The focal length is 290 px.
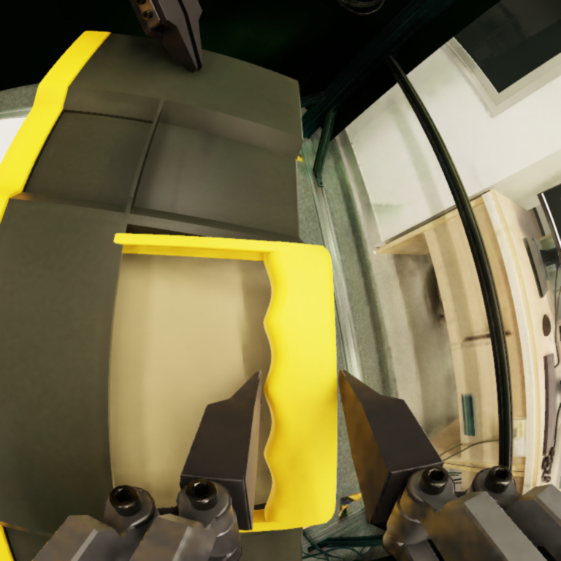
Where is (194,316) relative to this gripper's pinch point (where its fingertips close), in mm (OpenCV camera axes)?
(-42, -20, 9)

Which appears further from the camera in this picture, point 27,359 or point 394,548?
point 27,359

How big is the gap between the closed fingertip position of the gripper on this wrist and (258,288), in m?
0.044

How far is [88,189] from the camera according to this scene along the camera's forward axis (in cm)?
10.0

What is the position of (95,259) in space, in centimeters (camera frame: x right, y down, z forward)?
(-6.5, -0.7, 8.8)

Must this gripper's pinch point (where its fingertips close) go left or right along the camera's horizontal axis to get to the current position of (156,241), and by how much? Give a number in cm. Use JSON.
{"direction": "left", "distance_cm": 5.1}

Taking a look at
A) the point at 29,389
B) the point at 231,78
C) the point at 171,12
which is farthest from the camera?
the point at 231,78

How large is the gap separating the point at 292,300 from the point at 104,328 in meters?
0.066

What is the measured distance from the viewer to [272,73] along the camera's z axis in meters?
0.159

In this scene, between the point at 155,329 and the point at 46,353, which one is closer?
the point at 46,353

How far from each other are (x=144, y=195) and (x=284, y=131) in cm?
8.3

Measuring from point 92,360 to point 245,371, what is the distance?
6.2cm

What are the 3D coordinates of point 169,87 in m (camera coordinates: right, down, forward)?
(-0.058, -0.101, 0.120)

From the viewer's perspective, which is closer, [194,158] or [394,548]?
[394,548]

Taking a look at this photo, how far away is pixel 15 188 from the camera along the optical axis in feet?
0.266

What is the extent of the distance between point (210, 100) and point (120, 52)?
2.69 inches

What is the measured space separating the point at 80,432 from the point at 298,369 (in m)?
0.079

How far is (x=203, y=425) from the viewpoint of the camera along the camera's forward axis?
6.0 cm

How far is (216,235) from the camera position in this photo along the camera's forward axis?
0.112m

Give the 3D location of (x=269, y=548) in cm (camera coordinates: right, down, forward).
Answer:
(-0.5, 11.9, 9.0)

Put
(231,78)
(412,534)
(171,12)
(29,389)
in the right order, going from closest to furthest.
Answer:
(412,534)
(29,389)
(171,12)
(231,78)

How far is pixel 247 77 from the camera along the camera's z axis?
0.147 metres

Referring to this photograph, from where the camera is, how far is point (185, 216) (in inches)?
4.51

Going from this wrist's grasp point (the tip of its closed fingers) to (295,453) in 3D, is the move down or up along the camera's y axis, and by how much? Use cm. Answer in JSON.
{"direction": "down", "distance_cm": 2.5}

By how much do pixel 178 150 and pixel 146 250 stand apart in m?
0.054

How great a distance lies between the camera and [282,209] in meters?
0.140

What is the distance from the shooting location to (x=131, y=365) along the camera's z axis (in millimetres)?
98
